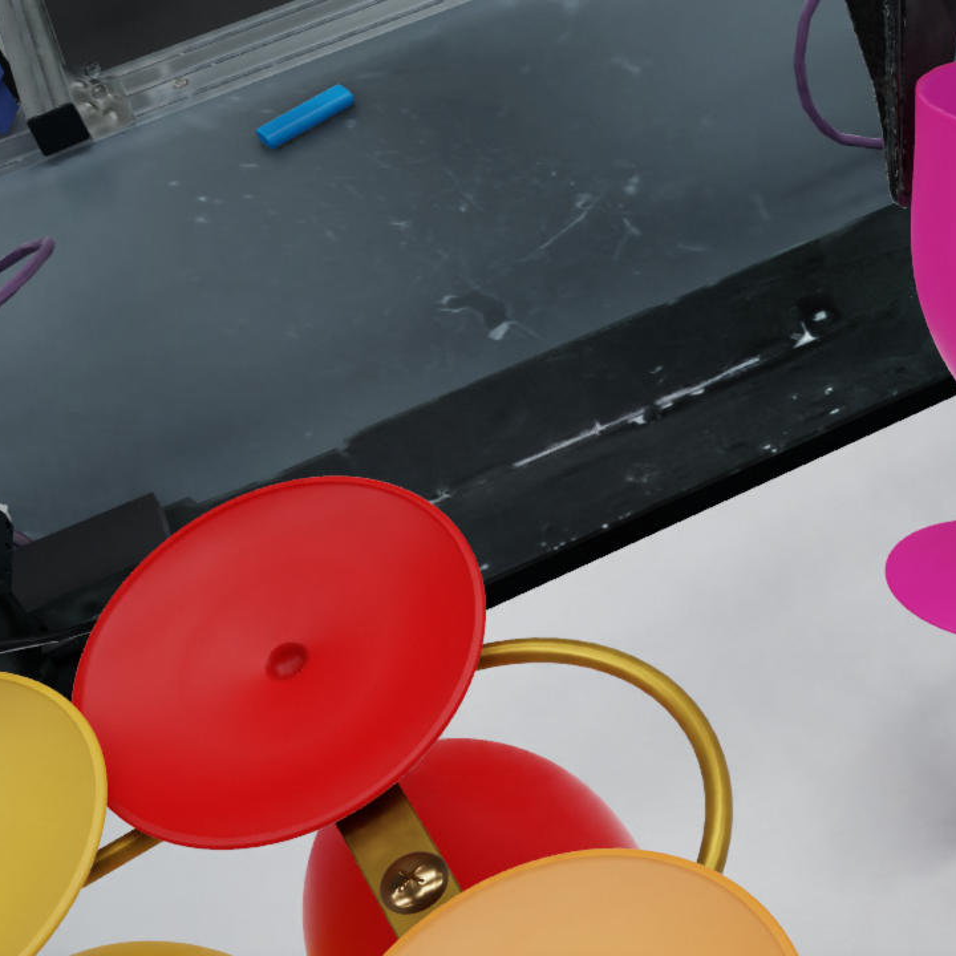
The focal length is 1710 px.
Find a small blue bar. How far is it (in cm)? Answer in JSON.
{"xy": [335, 102], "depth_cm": 106.0}
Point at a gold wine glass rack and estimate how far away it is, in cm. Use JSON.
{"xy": [602, 655], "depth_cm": 29.3}
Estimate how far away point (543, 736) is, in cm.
70.2
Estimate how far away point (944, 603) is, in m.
0.549
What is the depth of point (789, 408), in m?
0.818
